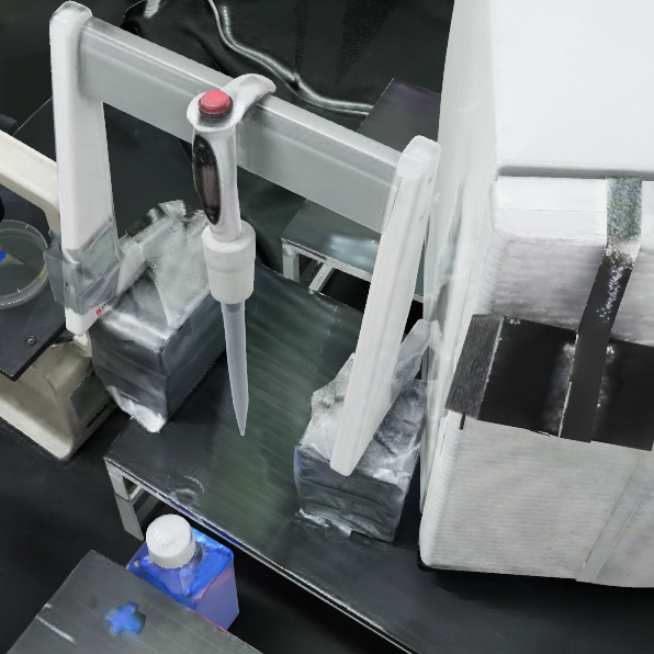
In this image, the depth of pixel (145, 629) is roughly 98.7 centimeters.
In camera coordinates, the stand at (156, 302) has a depth of 104.3 centimeters.
Along the camera's viewing axis, pixel (157, 592) is 100.7 centimeters out.
The actual distance between the stand at (156, 302) and pixel (145, 629) is close to 27.8 centimeters.
The camera is separated from pixel (176, 364) by 105.0 centimeters.
The distance from the camera to pixel (288, 136) is 80.3 centimeters.
The range from the camera to pixel (650, 227) is 63.5 centimeters.
The estimated distance from pixel (70, 189) to pixel (288, 136) is 21.0 centimeters.
